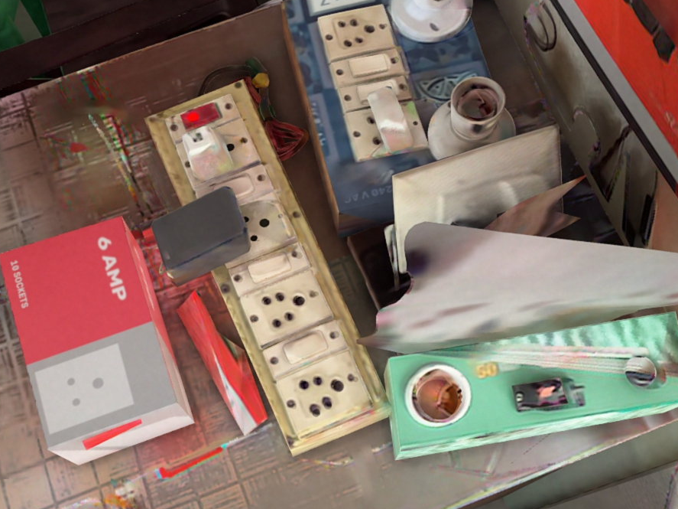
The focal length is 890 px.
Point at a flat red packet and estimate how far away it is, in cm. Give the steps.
Location: (208, 339)
Opposite edges: (191, 294), (259, 424)
Size in pixels = √((259 − 191)² + (424 − 294)²) = 147 px
Real size ≈ 11.3 cm
Distance = focal length × real size / size in pixels = 890 × 11.3 / 147 = 68.4 cm
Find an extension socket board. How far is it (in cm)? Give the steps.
Location: (275, 327)
Opposite edges: (194, 98), (344, 435)
Size in pixels = √((344 − 194)² + (435 − 98)²) = 369 px
Real size ≈ 29.3 cm
Distance = focal length × real size / size in pixels = 890 × 29.3 / 369 = 70.7 cm
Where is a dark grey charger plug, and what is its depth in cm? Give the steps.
Location: (212, 241)
Opposite edges: (160, 256), (242, 215)
Size in pixels = √((242 − 160)² + (256 − 215)²) = 92 px
Real size ≈ 6.7 cm
Distance = focal length × real size / size in pixels = 890 × 6.7 / 92 = 64.8 cm
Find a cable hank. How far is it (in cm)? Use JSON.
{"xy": [256, 77], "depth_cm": 77.5}
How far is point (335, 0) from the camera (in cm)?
76.2
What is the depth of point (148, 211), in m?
0.755
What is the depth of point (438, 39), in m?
0.743
